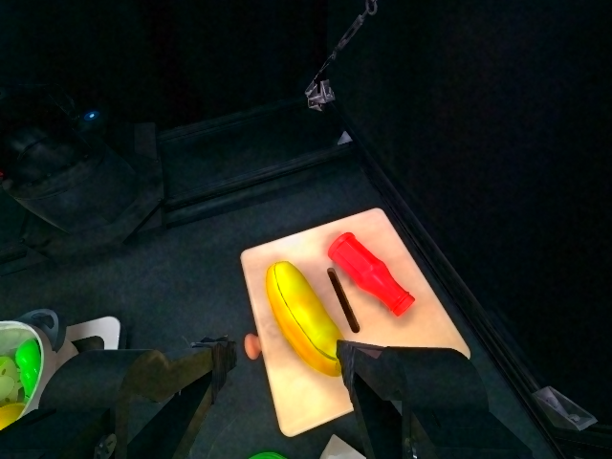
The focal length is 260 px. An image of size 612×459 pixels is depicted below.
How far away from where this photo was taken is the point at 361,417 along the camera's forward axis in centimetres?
9.9

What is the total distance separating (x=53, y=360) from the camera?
23.3 cm

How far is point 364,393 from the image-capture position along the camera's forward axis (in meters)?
0.11

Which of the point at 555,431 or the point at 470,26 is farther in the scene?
the point at 555,431

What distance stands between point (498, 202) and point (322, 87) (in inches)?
15.65

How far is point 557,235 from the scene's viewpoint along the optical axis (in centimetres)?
20.3

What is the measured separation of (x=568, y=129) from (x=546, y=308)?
153 mm

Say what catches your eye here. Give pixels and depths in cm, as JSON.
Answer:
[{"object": "yellow banana", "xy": [291, 306], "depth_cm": 18.6}]

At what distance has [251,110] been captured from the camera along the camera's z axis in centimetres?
52.6

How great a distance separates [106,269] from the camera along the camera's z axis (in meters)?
0.37

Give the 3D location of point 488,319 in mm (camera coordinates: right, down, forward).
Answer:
(205, 102, 295)

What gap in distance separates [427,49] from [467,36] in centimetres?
4.8

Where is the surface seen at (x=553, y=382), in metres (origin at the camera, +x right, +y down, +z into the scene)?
(0.240, 0.148, 0.254)

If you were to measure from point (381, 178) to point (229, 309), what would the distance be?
0.973 feet

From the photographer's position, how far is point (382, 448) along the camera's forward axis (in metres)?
0.09

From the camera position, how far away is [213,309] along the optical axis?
0.34m

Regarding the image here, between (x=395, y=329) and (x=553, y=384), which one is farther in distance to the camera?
(x=553, y=384)

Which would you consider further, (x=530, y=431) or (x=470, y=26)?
(x=530, y=431)
